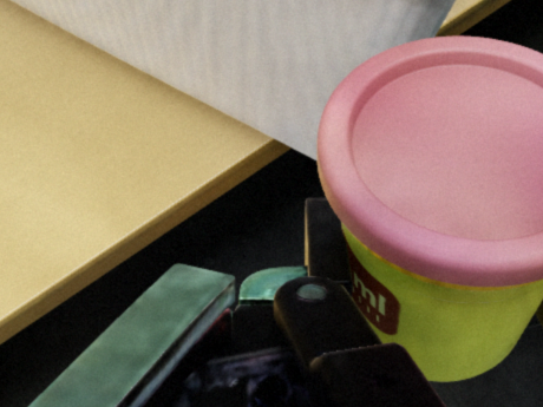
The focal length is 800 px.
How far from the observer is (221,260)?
1120 mm

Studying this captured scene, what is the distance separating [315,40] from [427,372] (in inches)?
5.26

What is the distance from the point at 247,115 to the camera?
0.354 m

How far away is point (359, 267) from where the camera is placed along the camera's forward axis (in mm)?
146

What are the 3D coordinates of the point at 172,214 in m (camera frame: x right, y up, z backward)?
(-0.045, -0.005, -0.364)

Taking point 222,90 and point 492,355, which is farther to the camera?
point 222,90

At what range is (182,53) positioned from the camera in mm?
328

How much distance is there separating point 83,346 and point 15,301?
0.765m

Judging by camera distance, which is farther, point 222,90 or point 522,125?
point 222,90

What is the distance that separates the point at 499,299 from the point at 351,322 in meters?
0.030

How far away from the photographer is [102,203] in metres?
0.355

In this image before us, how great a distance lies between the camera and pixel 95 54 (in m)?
0.378

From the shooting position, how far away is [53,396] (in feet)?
0.314

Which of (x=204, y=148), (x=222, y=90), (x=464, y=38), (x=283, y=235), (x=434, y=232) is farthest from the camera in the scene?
(x=283, y=235)

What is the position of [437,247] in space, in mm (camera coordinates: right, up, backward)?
(25, -6, -120)

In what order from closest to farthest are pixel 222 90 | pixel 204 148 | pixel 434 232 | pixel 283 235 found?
1. pixel 434 232
2. pixel 222 90
3. pixel 204 148
4. pixel 283 235

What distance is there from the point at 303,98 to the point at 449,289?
0.610 ft

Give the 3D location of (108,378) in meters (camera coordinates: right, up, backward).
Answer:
(-0.020, -0.022, -0.099)

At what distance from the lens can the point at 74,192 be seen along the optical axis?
0.356m

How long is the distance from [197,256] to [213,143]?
766 mm

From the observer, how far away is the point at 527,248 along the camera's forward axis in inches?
4.67

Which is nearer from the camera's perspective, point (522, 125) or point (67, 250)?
point (522, 125)

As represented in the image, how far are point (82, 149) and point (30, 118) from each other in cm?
2.9
